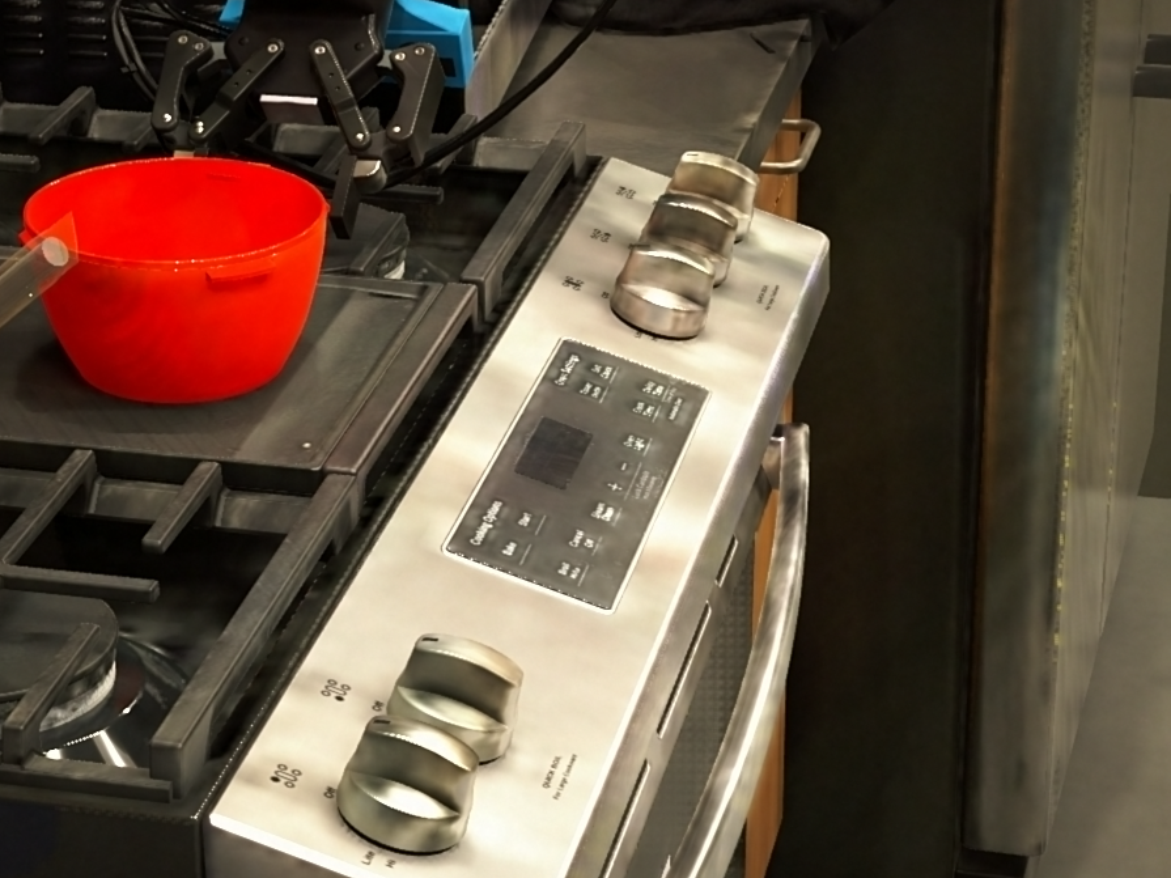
0.1 m of clearance, enough for the stove knob @ (x=414, y=779)? True or false? true
Please give distance of the red pot @ (x=164, y=258) from the translucent brown rod @ (x=34, y=262). Answer in m. Digits only. 0.34
Between the stove knob @ (x=414, y=779) and the stove grate @ (x=139, y=134), which is at greater depth? stove grate
